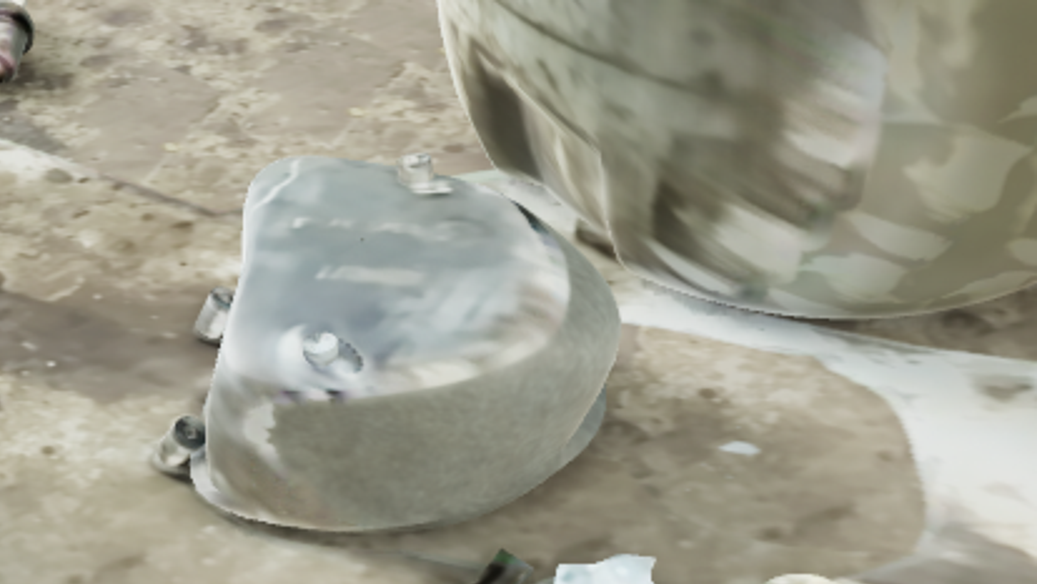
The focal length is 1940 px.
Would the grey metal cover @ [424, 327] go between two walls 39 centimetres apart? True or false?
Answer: true
